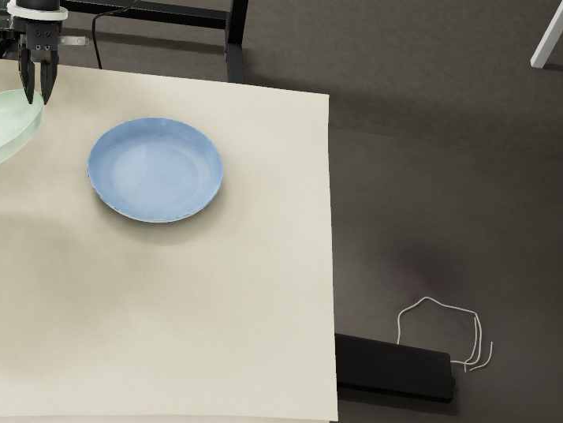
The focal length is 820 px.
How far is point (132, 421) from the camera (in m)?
0.977
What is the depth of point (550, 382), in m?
2.043
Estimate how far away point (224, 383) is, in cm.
102.7
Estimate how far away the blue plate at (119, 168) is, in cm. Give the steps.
Actual span: about 19.1 cm
Opposite edges: (87, 169), (222, 169)
Span in pixels = 222 - 87 = 135 px
Depth = focal length * actual span / span in pixels = 820 * 19.1 / 135 = 116.0 cm
